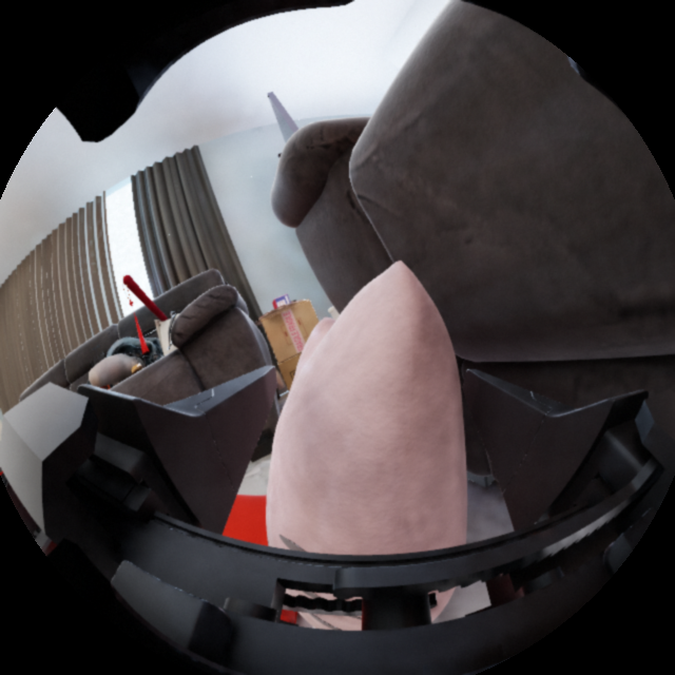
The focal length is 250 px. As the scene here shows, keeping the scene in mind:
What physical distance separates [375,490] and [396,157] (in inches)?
6.61

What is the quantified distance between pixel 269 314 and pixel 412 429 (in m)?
0.961

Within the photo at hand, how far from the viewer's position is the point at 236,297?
0.763m

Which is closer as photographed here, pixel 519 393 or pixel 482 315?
pixel 519 393

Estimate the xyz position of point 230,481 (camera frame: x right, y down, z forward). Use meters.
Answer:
(-0.035, 0.048, 0.069)

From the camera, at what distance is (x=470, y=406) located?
0.096m

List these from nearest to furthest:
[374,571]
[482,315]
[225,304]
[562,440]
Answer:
[374,571] < [562,440] < [482,315] < [225,304]

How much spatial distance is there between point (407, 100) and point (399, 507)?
190 millimetres

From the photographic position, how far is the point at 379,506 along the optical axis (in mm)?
72

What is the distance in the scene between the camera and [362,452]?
74mm

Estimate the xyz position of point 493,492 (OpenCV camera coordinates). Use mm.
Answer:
(208, 206, 245)

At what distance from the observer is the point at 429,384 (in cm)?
7.0

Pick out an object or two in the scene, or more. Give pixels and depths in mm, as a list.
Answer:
- pink pillow [373, 420]: 72 mm
- cardboard box [297, 330]: 1010 mm
- cream bag [165, 328]: 825 mm

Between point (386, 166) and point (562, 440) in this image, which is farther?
point (386, 166)

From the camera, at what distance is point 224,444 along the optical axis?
6.7 cm

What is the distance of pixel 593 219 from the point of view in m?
0.048

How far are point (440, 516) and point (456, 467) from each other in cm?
2.2

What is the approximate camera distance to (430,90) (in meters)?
0.074
